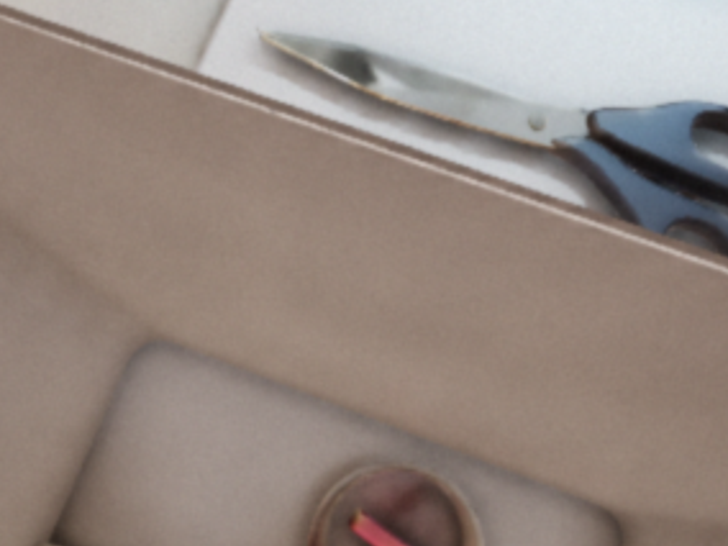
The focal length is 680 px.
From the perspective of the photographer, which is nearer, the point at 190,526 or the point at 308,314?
the point at 308,314

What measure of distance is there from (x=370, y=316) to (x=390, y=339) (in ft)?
0.04

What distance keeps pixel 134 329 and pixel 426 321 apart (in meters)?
0.18

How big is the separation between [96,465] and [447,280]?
22.6 cm

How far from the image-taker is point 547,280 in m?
0.08

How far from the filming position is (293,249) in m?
0.11

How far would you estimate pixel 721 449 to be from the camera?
122mm

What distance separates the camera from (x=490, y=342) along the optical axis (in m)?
0.12

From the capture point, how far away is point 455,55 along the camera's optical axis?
0.990ft

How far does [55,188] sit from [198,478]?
0.17m

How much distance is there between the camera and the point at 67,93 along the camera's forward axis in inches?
3.37

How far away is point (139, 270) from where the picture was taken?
170 mm

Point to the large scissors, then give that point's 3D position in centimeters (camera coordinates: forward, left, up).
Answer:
[644,149], at (27.3, -11.1, 4.8)

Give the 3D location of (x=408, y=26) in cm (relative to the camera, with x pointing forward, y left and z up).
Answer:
(30.6, -2.0, 10.6)

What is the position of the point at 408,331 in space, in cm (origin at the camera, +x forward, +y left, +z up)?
(12.8, -0.9, -1.2)

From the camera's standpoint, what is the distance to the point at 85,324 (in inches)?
9.59

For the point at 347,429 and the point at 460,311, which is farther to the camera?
the point at 347,429
